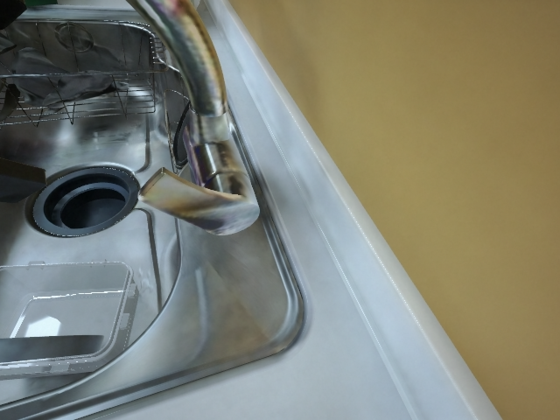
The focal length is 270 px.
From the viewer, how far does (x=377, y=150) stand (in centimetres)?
22.3

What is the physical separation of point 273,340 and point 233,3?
0.65 m

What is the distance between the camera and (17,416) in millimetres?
186

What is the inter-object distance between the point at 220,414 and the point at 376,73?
0.896 ft

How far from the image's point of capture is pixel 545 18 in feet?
0.37

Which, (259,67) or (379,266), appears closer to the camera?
(379,266)

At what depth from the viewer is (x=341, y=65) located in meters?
0.25

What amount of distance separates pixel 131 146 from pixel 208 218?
1.821 feet

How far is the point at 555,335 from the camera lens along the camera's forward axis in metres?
0.13

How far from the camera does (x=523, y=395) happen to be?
0.480 ft

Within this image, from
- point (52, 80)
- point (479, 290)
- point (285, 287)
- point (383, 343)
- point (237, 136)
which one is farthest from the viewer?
point (52, 80)

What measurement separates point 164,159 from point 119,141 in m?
0.13

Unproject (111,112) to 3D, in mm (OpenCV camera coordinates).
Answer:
(-441, -255, 714)

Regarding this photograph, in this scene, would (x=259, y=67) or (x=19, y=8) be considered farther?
(x=259, y=67)

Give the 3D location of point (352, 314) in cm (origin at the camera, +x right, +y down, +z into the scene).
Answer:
(6.5, 9.5, 25.0)

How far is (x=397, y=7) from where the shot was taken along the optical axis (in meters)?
0.18

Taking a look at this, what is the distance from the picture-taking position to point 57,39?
2.109 feet

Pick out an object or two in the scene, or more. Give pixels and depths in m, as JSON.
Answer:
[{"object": "silver faucet", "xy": [201, 134], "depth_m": 0.247}, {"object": "faucet lever handle", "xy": [218, 207], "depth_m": 0.198}]
